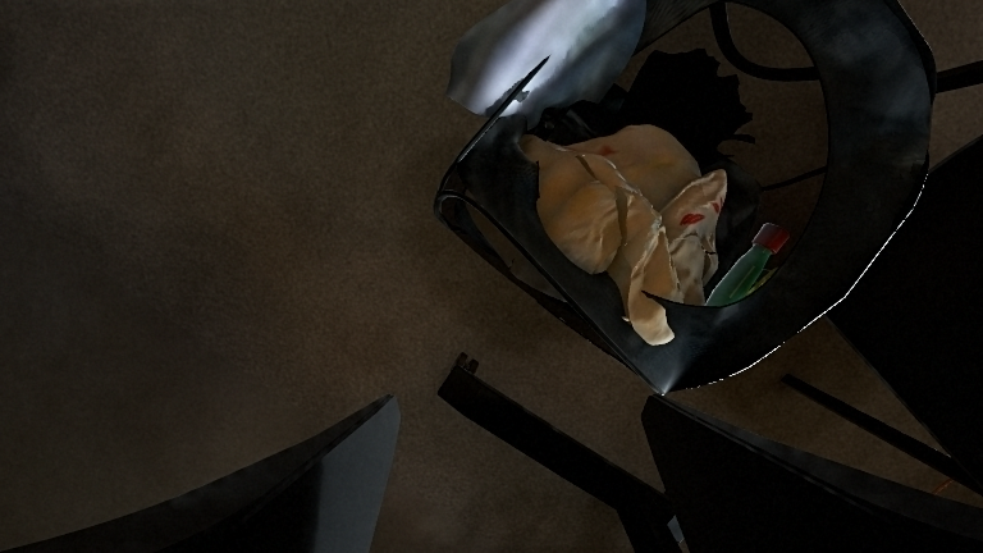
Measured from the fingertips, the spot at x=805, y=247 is 33.2cm away.
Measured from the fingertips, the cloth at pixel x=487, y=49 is 28.0cm away.
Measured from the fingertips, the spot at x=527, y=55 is 28.0cm away.
